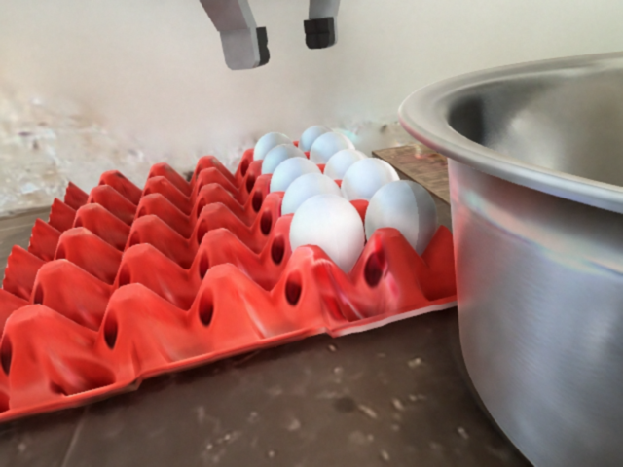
<question>Need depth of the white egg at (345, 224) from the camera.</question>
<answer>The camera is 0.223 m from the white egg at (345, 224).</answer>
<question>Need depth of the red egg tray at (115, 252) from the camera.</question>
<answer>The camera is 0.284 m from the red egg tray at (115, 252).</answer>
<question>Need depth of the surface at (301, 56) from the camera.</question>
<answer>The camera is 0.461 m from the surface at (301, 56).</answer>
